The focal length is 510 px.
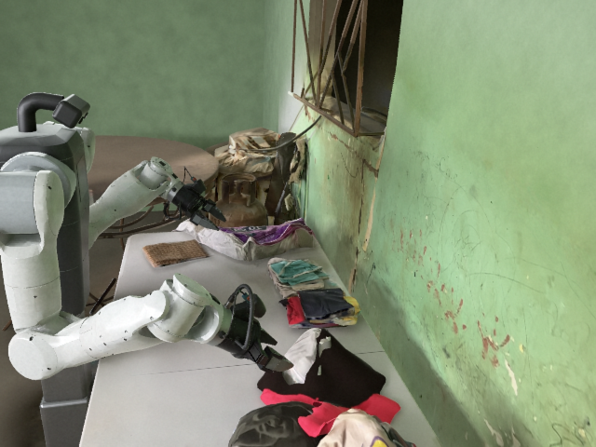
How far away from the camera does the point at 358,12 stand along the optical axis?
1.530 m

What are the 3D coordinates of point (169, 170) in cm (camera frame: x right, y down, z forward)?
(-40.0, -16.4, 159.6)

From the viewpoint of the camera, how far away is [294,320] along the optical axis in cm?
142.5

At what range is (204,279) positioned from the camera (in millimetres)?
1677

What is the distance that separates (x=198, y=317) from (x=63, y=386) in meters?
0.559

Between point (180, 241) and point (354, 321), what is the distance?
2.681ft

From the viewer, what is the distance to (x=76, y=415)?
126.1 centimetres

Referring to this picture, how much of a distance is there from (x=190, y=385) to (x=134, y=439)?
0.615 ft

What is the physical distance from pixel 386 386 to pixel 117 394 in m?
0.625

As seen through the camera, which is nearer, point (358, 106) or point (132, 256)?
point (358, 106)

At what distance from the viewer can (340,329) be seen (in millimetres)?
1442

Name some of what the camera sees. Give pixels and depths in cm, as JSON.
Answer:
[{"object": "folded teal garment", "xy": [289, 275], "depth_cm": 166.2}, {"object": "brown woven mat", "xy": [167, 253], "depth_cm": 182.9}, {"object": "folded navy garment", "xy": [338, 306], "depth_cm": 143.4}]

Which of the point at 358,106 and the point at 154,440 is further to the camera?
the point at 358,106

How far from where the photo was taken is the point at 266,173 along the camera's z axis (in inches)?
109.84

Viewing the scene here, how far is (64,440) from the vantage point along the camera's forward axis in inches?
50.42

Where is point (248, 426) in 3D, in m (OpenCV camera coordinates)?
(-0.097, 0.397, 0.996)

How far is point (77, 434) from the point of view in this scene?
4.206ft

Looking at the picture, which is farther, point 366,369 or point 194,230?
point 194,230
